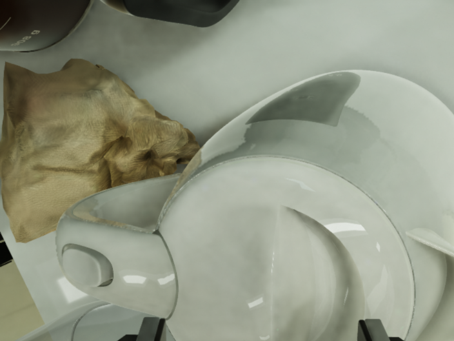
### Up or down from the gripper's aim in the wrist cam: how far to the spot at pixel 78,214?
16 mm up

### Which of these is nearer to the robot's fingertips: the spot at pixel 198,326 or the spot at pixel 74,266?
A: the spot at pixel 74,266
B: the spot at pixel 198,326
B

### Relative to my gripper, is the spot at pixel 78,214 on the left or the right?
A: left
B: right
A

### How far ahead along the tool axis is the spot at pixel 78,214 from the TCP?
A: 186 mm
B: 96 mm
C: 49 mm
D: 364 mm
B

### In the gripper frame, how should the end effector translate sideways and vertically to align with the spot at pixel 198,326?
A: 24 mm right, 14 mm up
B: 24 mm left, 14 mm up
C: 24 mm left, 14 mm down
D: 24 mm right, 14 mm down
C

